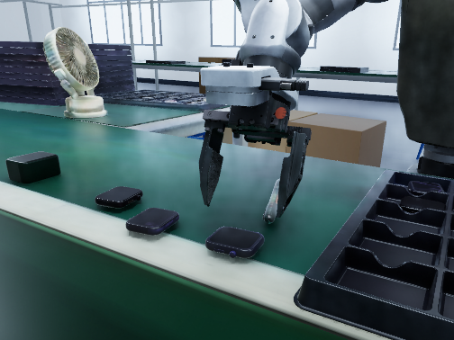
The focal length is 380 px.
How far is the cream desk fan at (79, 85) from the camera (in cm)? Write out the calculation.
Physical size ≈ 23.1 cm
Edge pixels: (59, 27), (90, 118)
Size in the image = sqrt((90 - 59)^2 + (118 - 27)^2) = 96 px
Distance from the camera = focal length * physical size / size in the image = 380 * 23.1 / 96 = 91.4 cm
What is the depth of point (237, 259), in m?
0.324
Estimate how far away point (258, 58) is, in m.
0.343
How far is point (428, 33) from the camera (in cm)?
51.7
